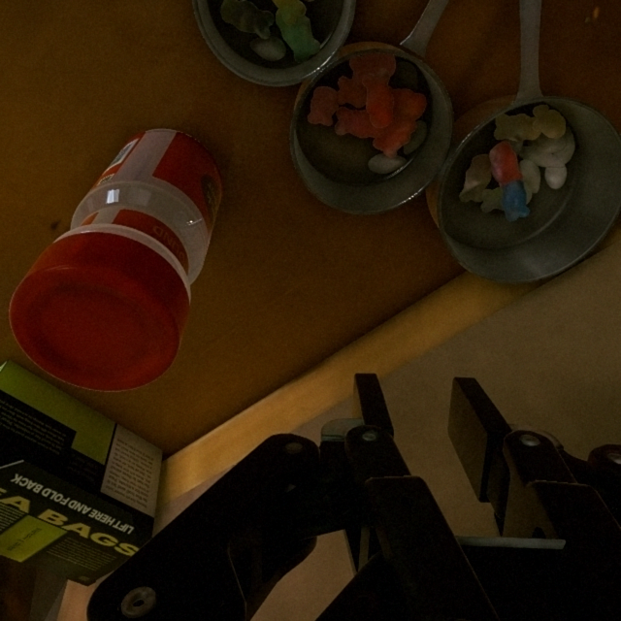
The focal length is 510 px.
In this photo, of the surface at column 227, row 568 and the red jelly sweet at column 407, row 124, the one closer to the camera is the surface at column 227, row 568.
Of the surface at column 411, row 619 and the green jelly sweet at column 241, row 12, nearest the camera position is the surface at column 411, row 619.
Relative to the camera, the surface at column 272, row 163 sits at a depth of 26.0 cm.
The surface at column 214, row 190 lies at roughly 23.8 cm from the camera.
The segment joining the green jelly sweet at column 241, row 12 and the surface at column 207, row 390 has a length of 23.5 cm.
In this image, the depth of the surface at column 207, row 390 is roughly 35.5 cm.
